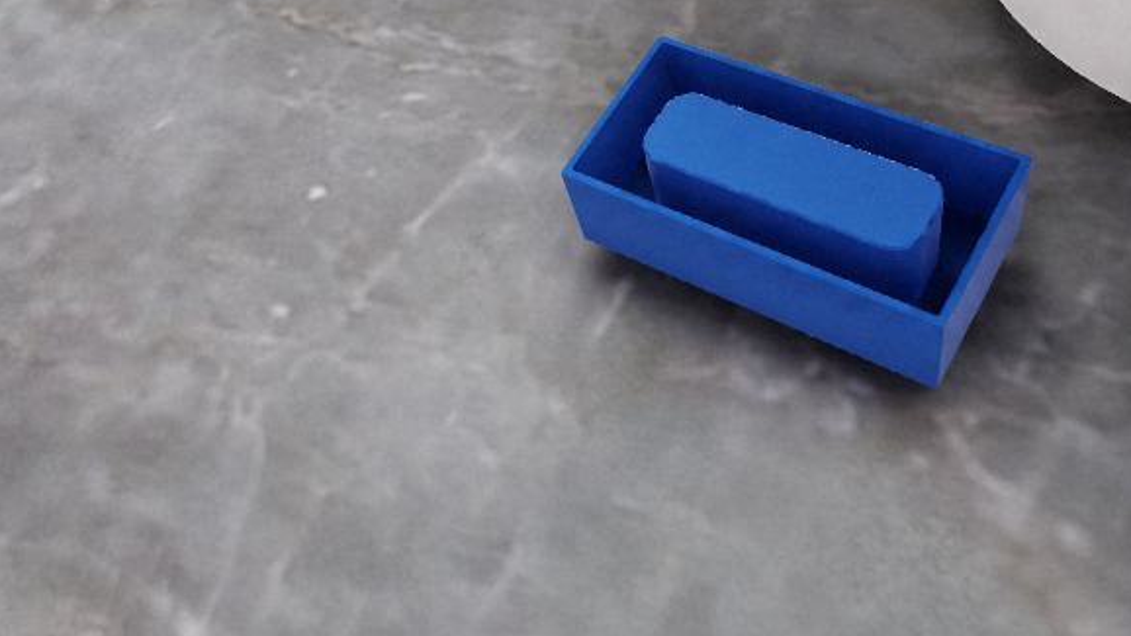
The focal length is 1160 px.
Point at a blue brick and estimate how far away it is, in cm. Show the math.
Position in the image: (908, 255)
Opposite edges: (604, 110), (993, 277)
Apparent span = √((993 - 604)² + (277 - 110)²) = 423 px
Physical span ≈ 6.6 cm
Depth = focal length × physical span / apparent span = 1160 × 6.6 / 423 = 18.1 cm
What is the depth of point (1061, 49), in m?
0.186
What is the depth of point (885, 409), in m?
0.178
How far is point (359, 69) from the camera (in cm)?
24.0
